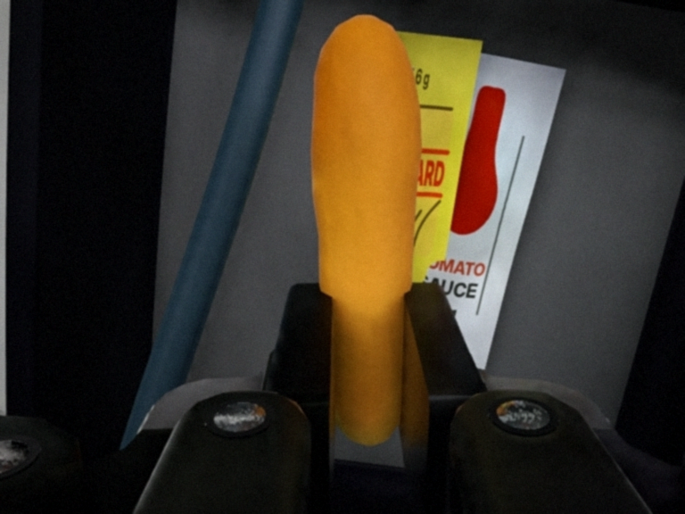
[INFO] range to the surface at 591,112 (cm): 17
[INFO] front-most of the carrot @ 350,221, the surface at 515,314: carrot @ 350,221
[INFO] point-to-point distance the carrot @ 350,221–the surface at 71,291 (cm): 8
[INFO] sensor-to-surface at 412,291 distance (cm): 10
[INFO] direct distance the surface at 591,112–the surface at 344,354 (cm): 11
